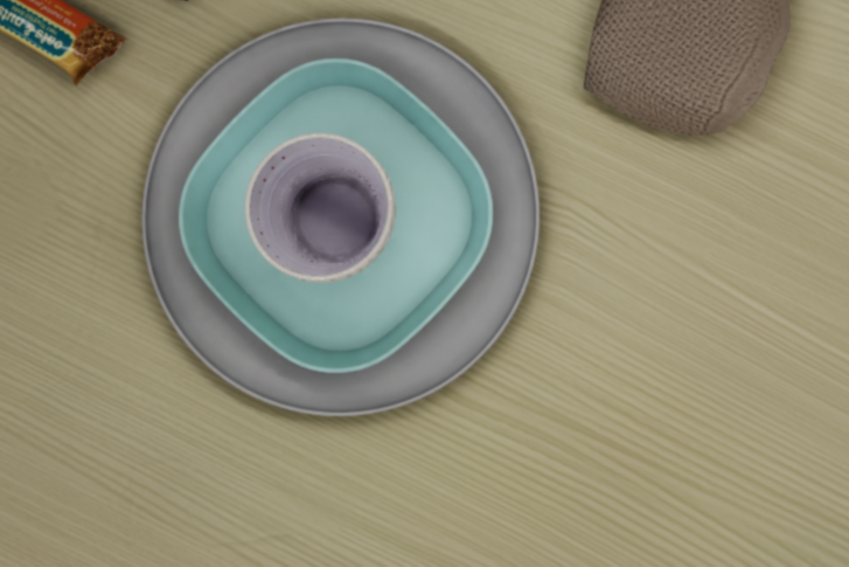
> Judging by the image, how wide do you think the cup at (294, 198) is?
~0.3 ft
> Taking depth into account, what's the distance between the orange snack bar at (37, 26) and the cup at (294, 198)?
~0.7 ft
